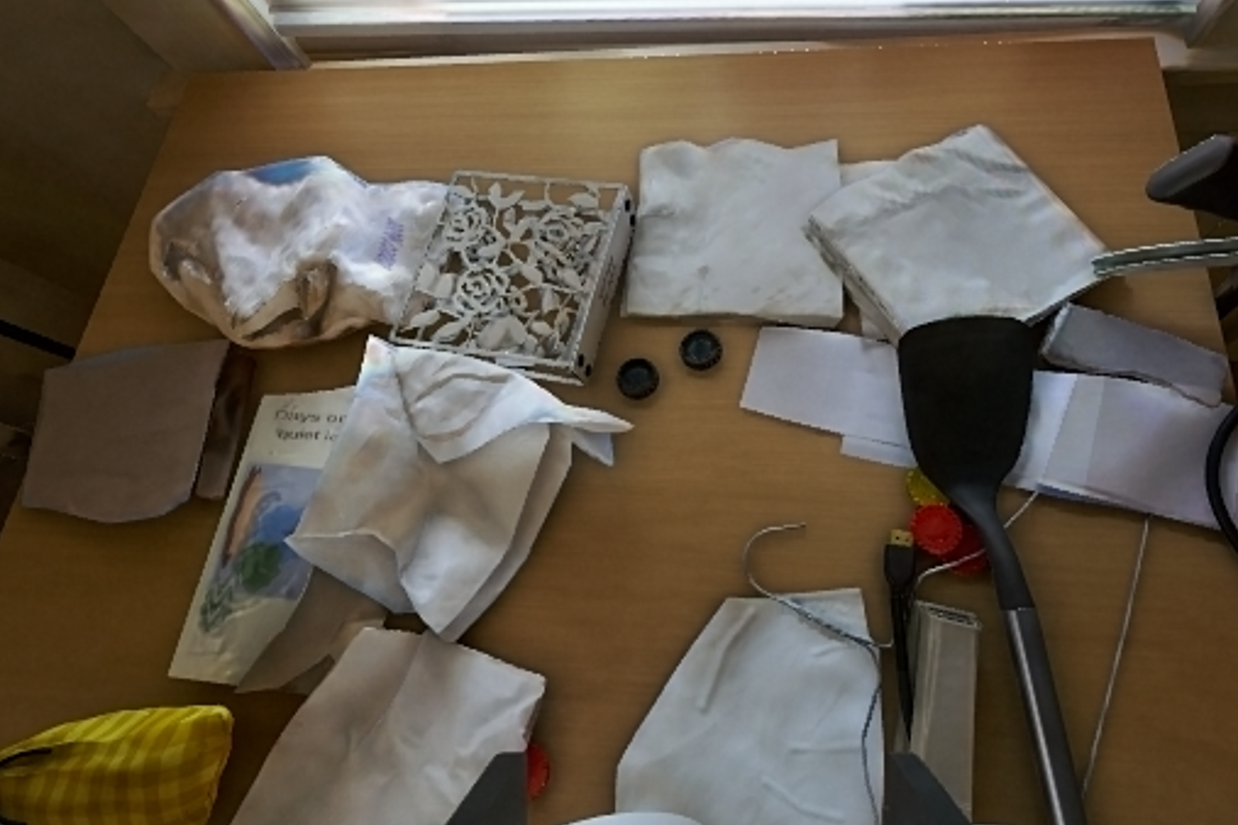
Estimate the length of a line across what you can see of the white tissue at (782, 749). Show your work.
Physical span: about 13.3 cm
Edge pixels: (662, 690), (866, 791)
Span in the image = sqrt((866 - 662)^2 + (791 - 690)^2) = 228 px
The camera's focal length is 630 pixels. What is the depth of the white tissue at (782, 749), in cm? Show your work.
Distance = focal length * physical span / span in the image = 630 * 13.3 / 228 = 36.8 cm
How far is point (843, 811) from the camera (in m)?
0.37
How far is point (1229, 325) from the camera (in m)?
1.09
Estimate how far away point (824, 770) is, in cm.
37.6
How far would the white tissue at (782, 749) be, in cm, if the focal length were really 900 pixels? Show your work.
Distance = focal length * physical span / span in the image = 900 * 13.3 / 228 = 52.5 cm
